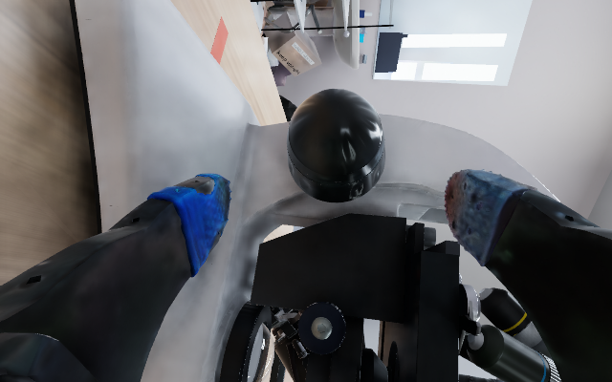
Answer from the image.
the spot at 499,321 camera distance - 18.7 cm
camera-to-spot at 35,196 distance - 13.8 cm
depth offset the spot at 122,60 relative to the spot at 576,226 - 6.0 cm
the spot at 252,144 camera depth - 21.4 cm
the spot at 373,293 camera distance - 17.7 cm
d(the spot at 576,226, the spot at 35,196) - 19.4 cm
